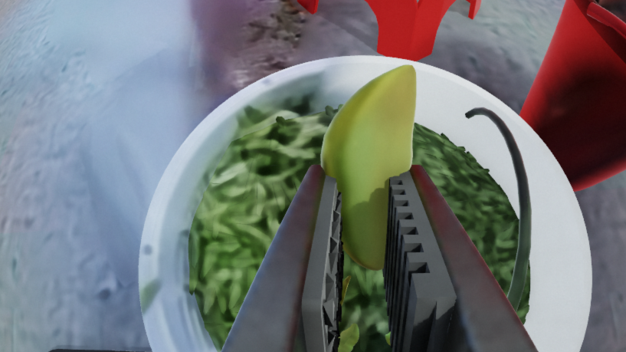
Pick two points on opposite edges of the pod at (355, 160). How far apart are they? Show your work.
Physical size ≈ 1.6 cm
Opposite edges: (320, 154), (407, 170)
Apparent size = √((407 - 320)² + (170 - 154)²) = 88 px
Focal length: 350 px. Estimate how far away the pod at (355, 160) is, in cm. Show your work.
Distance from the camera = focal length × physical size / apparent size = 350 × 1.6 / 88 = 6.4 cm
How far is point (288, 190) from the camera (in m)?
0.311
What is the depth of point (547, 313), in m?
0.285
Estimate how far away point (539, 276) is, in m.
0.316
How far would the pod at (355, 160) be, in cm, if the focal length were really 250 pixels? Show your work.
Distance from the camera = focal length × physical size / apparent size = 250 × 1.6 / 88 = 4.5 cm
